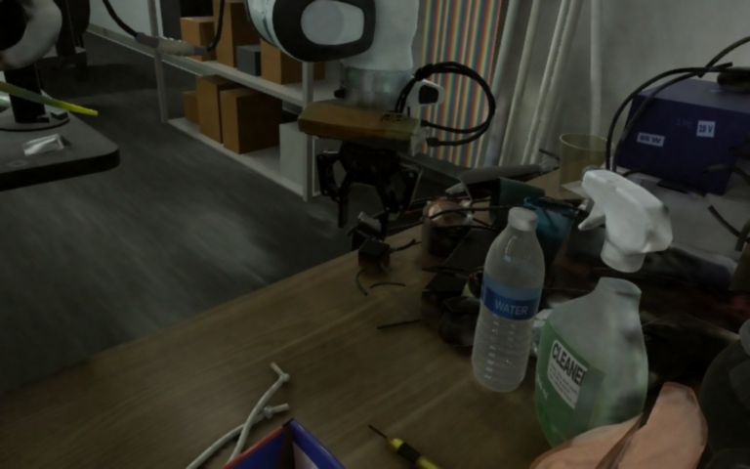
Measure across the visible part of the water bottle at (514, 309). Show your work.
Real span ≈ 5.6 cm
Edges: (480, 303), (536, 313)
Span in pixels = sqrt((536 - 480)^2 + (313 - 303)^2) = 57 px
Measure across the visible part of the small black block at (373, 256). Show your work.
Real span ≈ 5.0 cm
Edges: (372, 273), (375, 240)
Span in pixels = sqrt((375 - 372)^2 + (273 - 240)^2) = 33 px
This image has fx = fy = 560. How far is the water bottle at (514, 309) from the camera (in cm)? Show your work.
Depth = focal length * real span / span in pixels = 560 * 5.6 / 57 = 55.0 cm
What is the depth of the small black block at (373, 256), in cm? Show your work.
Depth = focal length * real span / span in pixels = 560 * 5.0 / 33 = 84.8 cm
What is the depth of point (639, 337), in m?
0.46
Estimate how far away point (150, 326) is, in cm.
161.9
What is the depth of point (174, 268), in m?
1.91
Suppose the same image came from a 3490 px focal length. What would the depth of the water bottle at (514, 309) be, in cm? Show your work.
Depth = focal length * real span / span in pixels = 3490 * 5.6 / 57 = 342.9 cm
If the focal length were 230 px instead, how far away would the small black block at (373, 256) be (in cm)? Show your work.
Depth = focal length * real span / span in pixels = 230 * 5.0 / 33 = 34.8 cm
